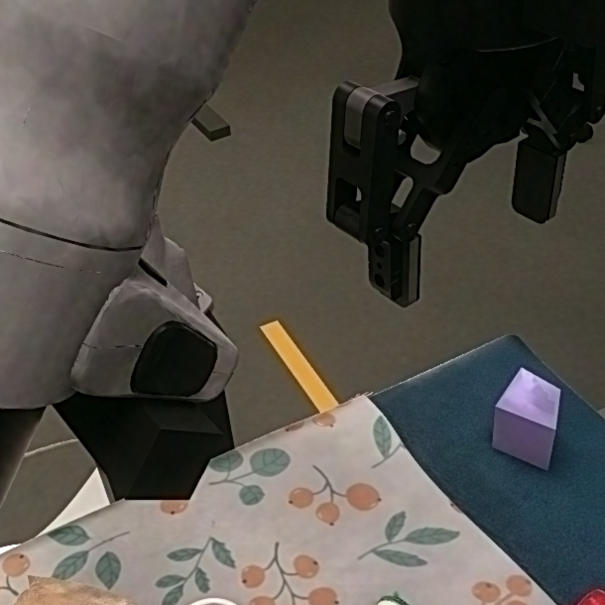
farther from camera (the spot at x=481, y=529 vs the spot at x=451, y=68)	The spot at x=481, y=529
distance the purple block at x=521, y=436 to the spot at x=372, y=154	45.7 centimetres
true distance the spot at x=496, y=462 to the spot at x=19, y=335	59.6 centimetres
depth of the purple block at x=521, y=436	71.3 centimetres
